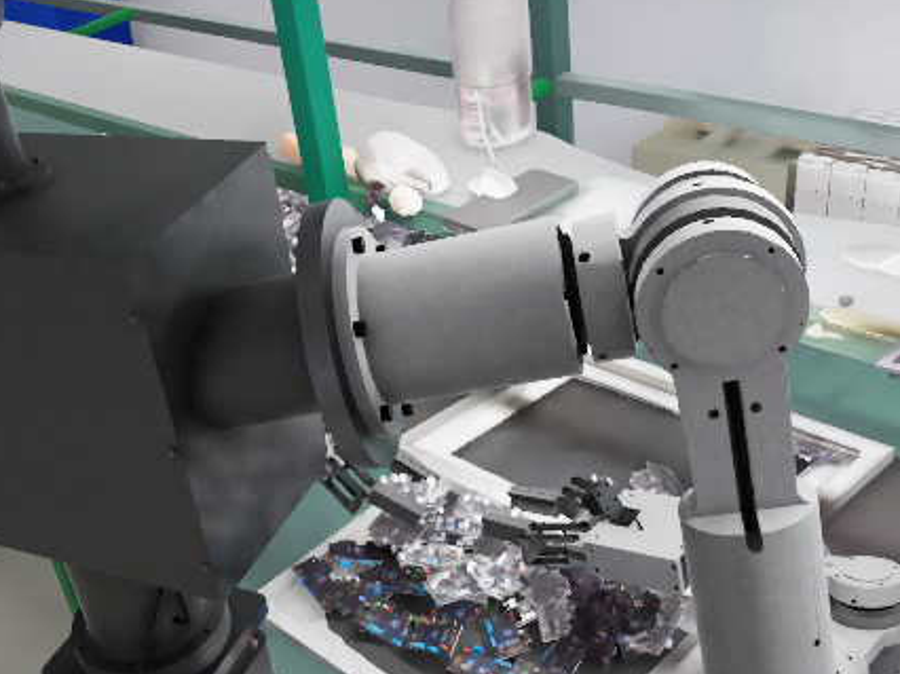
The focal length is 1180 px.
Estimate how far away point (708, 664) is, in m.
0.693
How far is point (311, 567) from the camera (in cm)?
141.0
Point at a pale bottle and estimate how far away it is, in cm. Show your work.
Pixel: (495, 87)
Edges: (452, 63), (527, 56)
Apparent size = √((527 − 452)² + (63 − 56)²) = 75 px
Physical size ≈ 8.4 cm
Depth = focal length × physical size ÷ apparent size = 1180 × 8.4 ÷ 75 = 132.2 cm
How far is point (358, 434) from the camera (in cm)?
67.8
